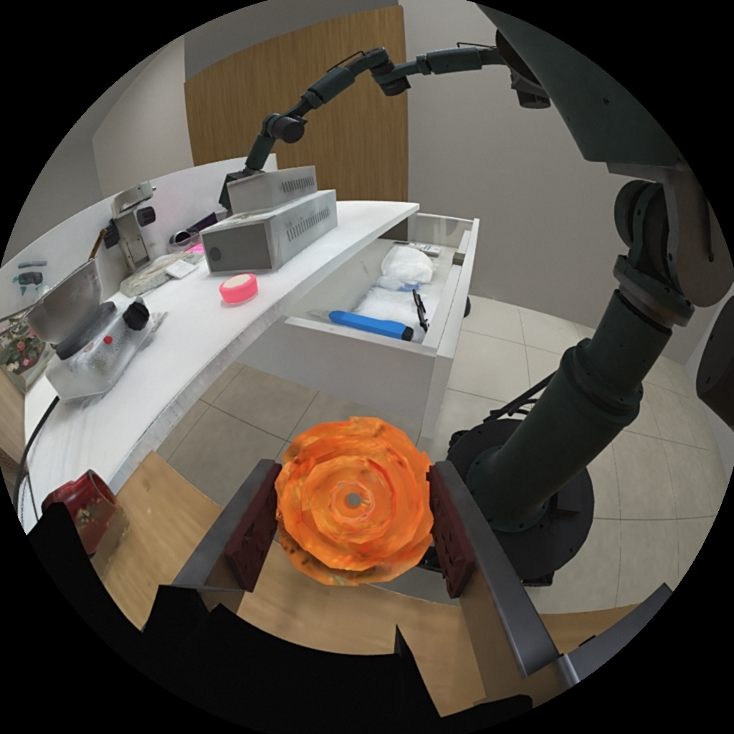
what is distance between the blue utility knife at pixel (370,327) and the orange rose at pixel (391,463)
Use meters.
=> 0.360 metres.
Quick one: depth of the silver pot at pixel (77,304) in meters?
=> 0.138 metres.
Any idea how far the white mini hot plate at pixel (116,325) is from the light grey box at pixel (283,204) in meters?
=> 0.313 metres.
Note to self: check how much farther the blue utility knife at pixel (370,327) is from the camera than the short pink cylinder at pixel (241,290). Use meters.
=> 0.163 metres.
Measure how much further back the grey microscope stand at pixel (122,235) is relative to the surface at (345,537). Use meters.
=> 0.299 metres.
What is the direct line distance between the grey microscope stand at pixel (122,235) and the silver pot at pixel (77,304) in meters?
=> 0.430 metres.
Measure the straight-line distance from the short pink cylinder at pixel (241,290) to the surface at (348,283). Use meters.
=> 0.344 metres.
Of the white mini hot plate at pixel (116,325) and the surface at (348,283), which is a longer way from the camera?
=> The surface at (348,283).
